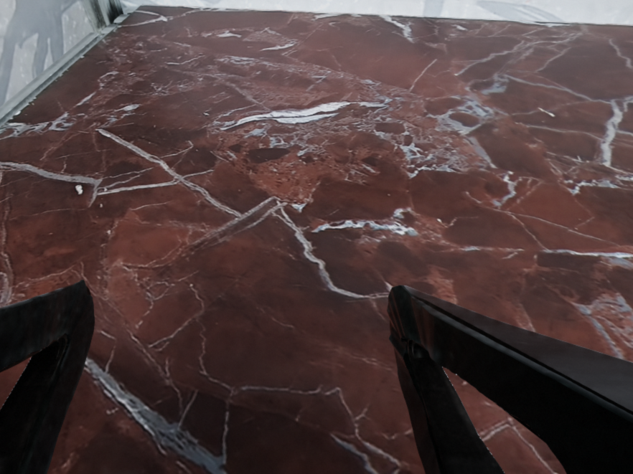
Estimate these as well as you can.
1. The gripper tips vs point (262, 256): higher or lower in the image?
lower
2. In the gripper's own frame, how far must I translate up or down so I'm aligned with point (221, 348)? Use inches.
down: 2.2 in
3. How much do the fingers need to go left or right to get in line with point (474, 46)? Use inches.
right: 7.6 in
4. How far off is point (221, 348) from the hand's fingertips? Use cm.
7.7 cm
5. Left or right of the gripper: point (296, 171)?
right
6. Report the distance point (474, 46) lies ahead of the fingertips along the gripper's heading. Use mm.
283 mm
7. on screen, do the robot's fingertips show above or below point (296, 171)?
below
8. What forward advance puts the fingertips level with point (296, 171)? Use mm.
150 mm
